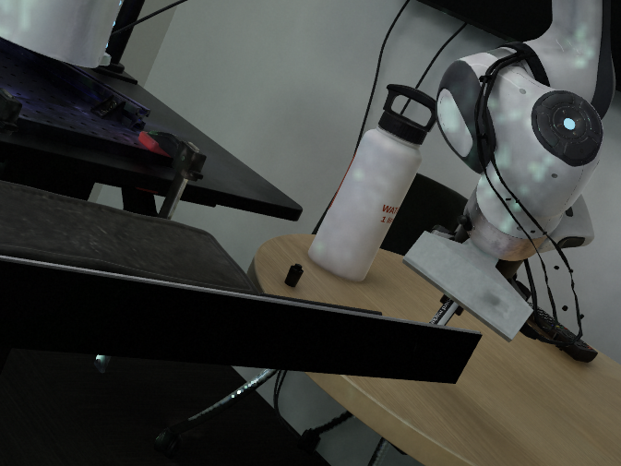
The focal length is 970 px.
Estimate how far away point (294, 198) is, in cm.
261.5
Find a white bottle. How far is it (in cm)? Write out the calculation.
Pixel: (379, 177)
Opposite edges: (331, 273), (398, 136)
Size in pixels = √((398 - 331)² + (273 - 136)²) = 153 px
Actual size ≈ 21.4 cm
Depth = focal length × actual size / size in pixels = 970 × 21.4 / 153 = 135.7 cm
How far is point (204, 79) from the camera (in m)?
2.953
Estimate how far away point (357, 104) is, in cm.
250.9
